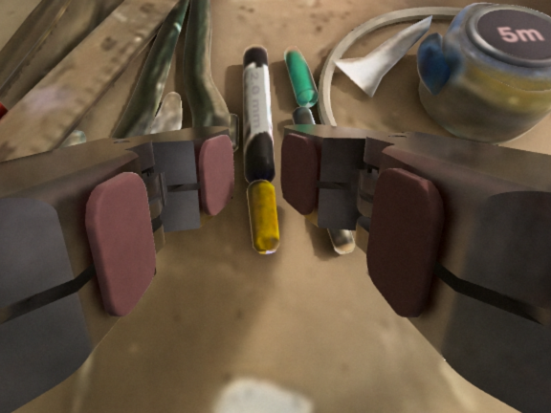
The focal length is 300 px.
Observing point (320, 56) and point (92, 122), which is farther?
point (320, 56)

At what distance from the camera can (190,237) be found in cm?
15.6

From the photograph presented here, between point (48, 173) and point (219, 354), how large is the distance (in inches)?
4.27

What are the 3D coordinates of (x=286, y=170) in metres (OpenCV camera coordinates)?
(0.004, -0.015, 0.132)

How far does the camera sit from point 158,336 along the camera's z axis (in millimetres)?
134

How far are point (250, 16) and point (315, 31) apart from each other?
54mm

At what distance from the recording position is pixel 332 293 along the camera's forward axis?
0.148 metres

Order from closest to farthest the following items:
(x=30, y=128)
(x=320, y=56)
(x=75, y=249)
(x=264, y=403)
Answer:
(x=75, y=249) → (x=264, y=403) → (x=30, y=128) → (x=320, y=56)

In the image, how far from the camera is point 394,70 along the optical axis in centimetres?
22.2

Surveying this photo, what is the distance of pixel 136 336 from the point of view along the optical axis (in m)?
0.133

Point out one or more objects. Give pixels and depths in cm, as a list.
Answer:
- pen [302, 88]: 19.1 cm
- tape measure [485, 44]: 17.6 cm

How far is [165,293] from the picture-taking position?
5.62 inches

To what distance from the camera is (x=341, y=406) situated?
0.418ft

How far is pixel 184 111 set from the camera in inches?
7.71

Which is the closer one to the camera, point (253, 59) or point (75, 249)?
point (75, 249)

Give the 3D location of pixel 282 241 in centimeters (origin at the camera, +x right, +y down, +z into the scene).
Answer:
(0.3, 1.8, 15.9)

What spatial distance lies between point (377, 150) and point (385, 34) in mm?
197

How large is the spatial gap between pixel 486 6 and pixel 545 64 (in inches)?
2.17
